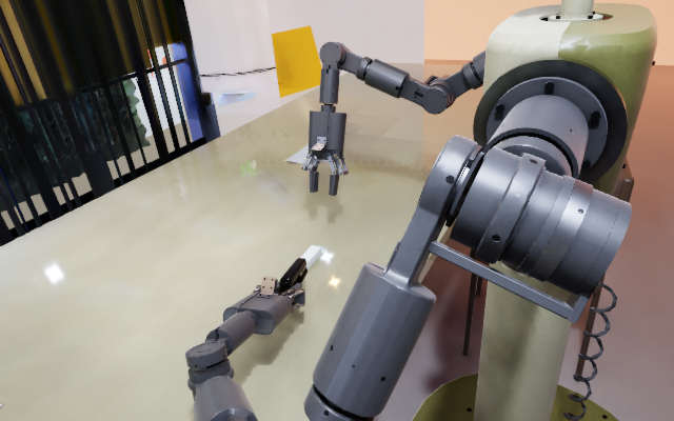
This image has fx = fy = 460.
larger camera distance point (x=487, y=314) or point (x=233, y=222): point (x=233, y=222)
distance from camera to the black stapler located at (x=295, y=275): 99.5 cm
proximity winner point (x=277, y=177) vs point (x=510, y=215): point (x=510, y=215)
